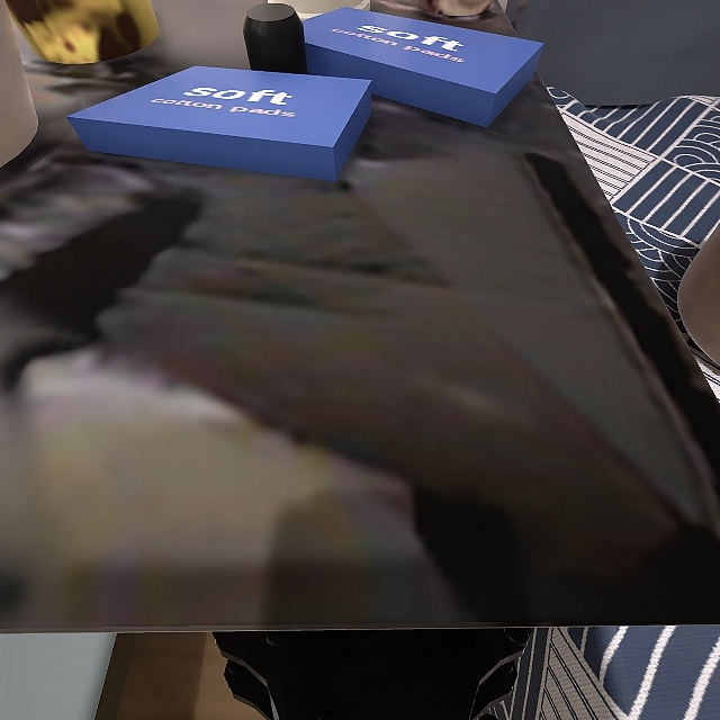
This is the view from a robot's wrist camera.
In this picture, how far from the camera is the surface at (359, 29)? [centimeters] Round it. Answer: 18
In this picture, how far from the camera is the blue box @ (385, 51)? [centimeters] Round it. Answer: 17
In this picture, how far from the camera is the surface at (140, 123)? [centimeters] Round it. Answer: 14
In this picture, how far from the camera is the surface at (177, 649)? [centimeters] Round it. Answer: 73
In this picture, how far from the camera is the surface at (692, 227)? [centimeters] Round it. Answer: 23
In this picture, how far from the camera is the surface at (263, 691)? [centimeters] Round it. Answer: 11
